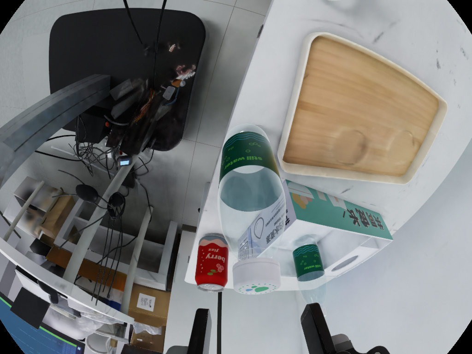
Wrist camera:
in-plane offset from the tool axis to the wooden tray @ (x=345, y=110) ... Right 132 mm / up 129 mm
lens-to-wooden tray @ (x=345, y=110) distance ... 213 mm
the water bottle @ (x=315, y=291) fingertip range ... 269 mm
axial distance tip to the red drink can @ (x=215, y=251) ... 224 mm
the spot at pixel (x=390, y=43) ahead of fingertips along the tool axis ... 124 mm
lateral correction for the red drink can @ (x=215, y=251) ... Left
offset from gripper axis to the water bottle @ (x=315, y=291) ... Right 137 mm / down 183 mm
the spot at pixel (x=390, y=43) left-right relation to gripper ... Right
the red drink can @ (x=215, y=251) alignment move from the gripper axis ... Left 55 mm / down 140 mm
